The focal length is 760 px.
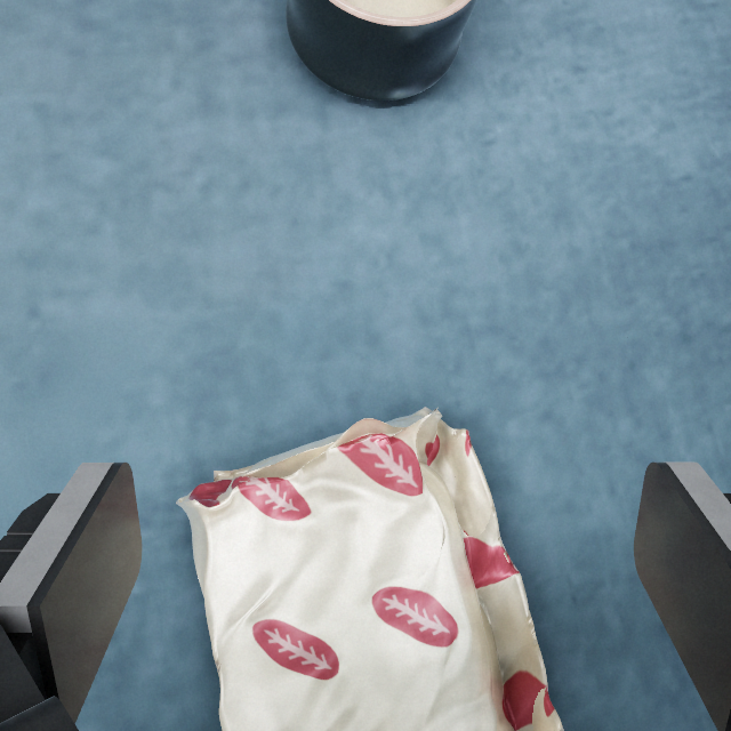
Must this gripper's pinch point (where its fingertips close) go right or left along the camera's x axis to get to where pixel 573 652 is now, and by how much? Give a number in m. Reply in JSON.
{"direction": "right", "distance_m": 0.055}

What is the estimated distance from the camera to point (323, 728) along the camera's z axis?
17.6cm

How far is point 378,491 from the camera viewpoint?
0.19m

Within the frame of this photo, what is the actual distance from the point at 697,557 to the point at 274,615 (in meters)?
0.11

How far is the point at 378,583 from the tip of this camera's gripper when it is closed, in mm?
65

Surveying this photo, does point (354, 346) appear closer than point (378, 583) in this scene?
No

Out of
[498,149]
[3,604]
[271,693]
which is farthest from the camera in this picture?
[498,149]

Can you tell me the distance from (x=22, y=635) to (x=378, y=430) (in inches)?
4.33

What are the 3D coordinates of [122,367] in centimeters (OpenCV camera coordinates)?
(-6.9, 0.0, 21.6)

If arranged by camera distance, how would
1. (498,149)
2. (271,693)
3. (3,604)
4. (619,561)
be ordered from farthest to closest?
1. (498,149)
2. (619,561)
3. (271,693)
4. (3,604)

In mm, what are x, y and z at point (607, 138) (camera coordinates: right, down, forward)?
(80, -76, 254)

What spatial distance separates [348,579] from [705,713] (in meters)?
0.11

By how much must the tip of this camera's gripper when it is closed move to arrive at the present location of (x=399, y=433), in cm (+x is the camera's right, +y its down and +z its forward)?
(0.4, -0.5, 5.4)

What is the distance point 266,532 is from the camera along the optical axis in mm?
186

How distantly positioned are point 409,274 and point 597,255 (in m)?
0.06

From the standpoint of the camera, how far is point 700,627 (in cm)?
10.6

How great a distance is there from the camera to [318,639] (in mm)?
184

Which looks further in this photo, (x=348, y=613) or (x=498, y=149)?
(x=498, y=149)

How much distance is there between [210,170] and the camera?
0.764 ft

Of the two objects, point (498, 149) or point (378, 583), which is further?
point (498, 149)

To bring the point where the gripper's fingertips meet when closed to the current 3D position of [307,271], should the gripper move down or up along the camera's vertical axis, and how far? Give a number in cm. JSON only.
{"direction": "up", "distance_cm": 5.0}

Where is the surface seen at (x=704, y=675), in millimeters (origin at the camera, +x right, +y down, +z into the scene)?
(47, 43, 105)

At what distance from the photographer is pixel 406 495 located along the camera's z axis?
19.3 centimetres

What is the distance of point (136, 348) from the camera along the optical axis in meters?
0.22

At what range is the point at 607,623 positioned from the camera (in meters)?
0.22

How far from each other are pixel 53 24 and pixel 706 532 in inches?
9.24

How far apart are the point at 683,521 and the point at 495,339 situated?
12.5 centimetres
